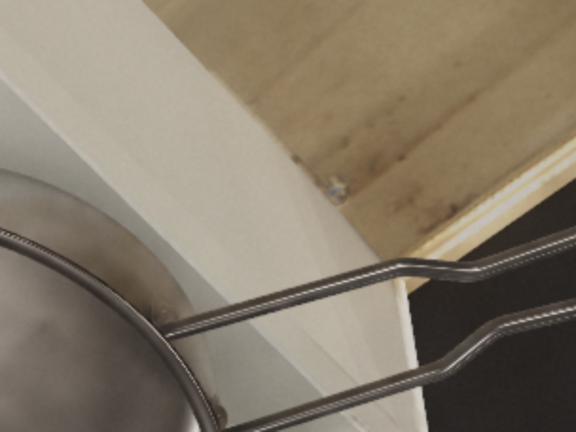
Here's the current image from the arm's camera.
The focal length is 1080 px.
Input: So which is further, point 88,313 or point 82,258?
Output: Point 88,313
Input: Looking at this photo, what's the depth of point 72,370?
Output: Around 0.192 metres
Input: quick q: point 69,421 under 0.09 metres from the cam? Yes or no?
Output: No
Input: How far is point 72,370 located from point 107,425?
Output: Around 0.013 metres
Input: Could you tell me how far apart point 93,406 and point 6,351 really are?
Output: Around 0.019 metres
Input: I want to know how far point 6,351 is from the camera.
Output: Around 0.190 metres
